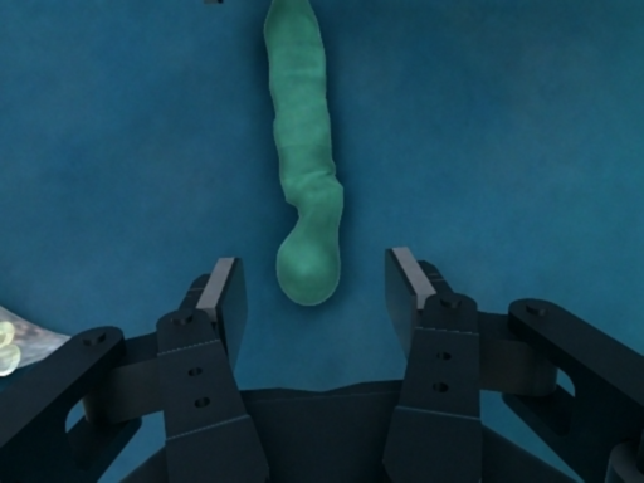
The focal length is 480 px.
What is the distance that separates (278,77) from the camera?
0.632ft

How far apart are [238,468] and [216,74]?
18.0cm

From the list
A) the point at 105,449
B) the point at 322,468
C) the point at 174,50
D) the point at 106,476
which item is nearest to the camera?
the point at 322,468

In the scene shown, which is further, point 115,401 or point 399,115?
point 399,115

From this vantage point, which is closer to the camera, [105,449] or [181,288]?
[105,449]

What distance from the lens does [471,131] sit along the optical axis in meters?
0.205

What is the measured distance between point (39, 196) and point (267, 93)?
0.103 metres

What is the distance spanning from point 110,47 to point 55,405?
16.9 cm

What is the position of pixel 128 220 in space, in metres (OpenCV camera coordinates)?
(-0.079, -0.009, 0.197)

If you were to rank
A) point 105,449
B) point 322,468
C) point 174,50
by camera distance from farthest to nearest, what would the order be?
point 174,50 > point 105,449 > point 322,468

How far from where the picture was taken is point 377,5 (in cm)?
21.2

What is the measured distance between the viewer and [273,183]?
0.200 meters

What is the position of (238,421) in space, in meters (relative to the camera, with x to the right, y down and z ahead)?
(-0.012, 0.026, 0.068)

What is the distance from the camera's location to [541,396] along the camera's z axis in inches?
4.33

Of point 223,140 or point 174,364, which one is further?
point 223,140

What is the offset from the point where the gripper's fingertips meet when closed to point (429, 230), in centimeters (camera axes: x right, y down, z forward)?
(4.7, -1.9, 4.5)

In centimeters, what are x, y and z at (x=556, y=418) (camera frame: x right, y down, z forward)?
(5.1, 3.8, 10.3)

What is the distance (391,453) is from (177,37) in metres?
0.199

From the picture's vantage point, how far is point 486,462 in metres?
0.070

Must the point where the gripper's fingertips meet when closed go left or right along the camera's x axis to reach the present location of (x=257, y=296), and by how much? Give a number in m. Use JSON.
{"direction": "left", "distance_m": 0.024}

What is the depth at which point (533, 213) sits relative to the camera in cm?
20.2

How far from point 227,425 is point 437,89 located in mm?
179

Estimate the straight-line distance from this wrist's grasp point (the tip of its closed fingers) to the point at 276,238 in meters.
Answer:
0.048

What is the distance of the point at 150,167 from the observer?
200 millimetres

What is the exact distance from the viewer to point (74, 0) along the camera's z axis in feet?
0.683

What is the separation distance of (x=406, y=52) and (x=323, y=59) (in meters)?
0.039

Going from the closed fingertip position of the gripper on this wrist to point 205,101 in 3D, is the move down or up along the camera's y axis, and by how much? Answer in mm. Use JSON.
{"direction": "up", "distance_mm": 74}
